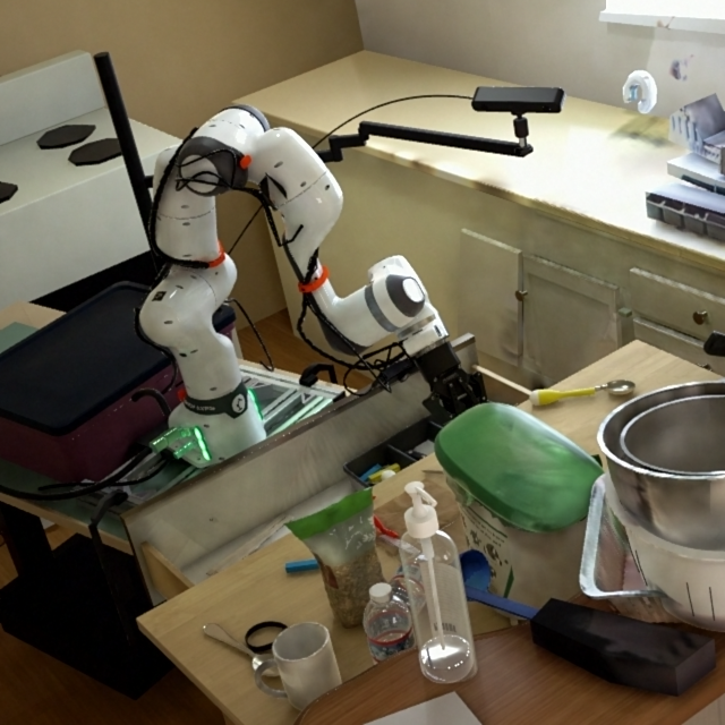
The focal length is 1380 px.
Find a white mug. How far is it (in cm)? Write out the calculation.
Location: (309, 646)
Opposite edges: (261, 692), (331, 644)
Size in the image = √((331 - 261)² + (692 - 644)²) = 85 px
Physical size ≈ 11.5 cm
Depth = focal length · physical size / size in the image = 1380 · 11.5 / 85 = 186.7 cm
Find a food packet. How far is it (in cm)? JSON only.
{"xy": [347, 536], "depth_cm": 194.2}
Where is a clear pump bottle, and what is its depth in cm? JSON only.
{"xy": [448, 644], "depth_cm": 161.4}
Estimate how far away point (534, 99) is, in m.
2.531
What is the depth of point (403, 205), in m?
3.815
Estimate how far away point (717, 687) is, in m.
1.580
